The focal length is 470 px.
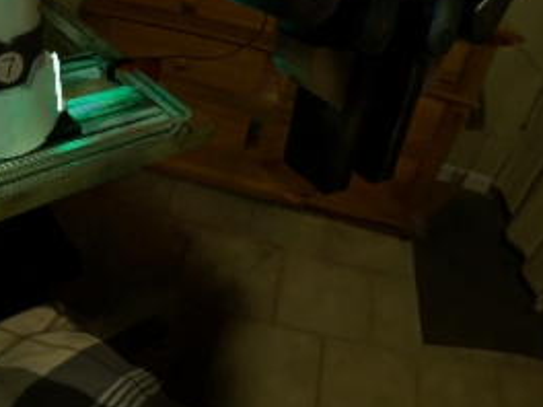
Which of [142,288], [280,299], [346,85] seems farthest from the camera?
[280,299]

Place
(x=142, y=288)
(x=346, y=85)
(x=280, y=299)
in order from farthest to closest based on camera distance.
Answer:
(x=280, y=299) → (x=142, y=288) → (x=346, y=85)

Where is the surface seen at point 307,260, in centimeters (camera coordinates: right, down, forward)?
(12.2, 18.9, 155.9)

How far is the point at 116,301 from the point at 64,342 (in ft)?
2.521

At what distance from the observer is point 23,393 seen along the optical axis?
1.222 ft

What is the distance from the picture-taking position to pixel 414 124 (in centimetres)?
142.1

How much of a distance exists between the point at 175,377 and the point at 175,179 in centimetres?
79.3

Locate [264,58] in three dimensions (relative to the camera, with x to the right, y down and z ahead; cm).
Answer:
(-1.6, -43.1, 134.7)

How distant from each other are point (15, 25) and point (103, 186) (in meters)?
1.242

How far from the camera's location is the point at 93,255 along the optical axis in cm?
134.1

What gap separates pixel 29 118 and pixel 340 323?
113.9cm

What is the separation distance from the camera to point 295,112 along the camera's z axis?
0.406 ft

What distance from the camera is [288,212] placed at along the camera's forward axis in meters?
1.716

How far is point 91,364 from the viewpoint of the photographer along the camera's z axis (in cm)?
47.4

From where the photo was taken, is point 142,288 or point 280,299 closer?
point 142,288

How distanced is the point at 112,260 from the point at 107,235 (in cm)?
10.4

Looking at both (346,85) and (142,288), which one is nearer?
(346,85)

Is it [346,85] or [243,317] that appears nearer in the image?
[346,85]

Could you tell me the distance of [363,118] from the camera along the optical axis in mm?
111

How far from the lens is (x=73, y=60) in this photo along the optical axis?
66.6 cm

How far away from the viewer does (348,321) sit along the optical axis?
55.21 inches

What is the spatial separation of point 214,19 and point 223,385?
1.021m

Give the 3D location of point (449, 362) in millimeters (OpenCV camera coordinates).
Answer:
(569, 507, 1359)
